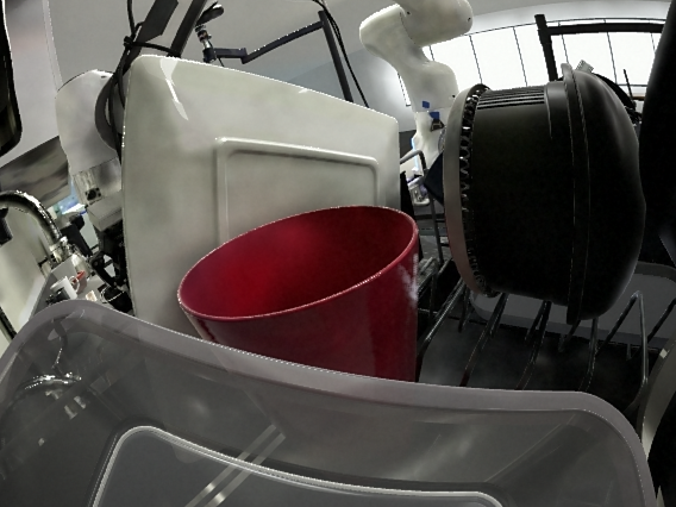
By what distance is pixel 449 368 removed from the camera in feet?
0.76

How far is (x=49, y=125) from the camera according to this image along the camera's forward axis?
1.688ft

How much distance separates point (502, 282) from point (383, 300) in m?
0.06

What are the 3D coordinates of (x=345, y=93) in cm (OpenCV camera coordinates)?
(1.7, -43.7, 79.0)

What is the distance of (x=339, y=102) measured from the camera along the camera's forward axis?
171mm

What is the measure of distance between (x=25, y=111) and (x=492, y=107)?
0.96m

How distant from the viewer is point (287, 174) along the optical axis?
143 mm

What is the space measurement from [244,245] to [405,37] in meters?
0.60

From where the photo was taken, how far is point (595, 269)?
0.07 m

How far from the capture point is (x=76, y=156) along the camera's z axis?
1.013 ft

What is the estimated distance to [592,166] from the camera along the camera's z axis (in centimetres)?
5.9

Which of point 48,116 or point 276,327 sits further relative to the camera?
point 48,116

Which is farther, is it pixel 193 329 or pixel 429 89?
pixel 429 89

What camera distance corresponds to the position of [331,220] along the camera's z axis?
0.13 meters

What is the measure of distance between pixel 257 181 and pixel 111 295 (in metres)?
0.74

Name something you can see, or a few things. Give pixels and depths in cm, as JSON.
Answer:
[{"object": "gooseneck tap spout", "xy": [55, 238], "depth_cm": 23.3}]

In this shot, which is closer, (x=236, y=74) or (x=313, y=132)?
(x=236, y=74)

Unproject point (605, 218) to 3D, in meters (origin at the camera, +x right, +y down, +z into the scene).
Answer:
(0.066, -0.009, 0.059)
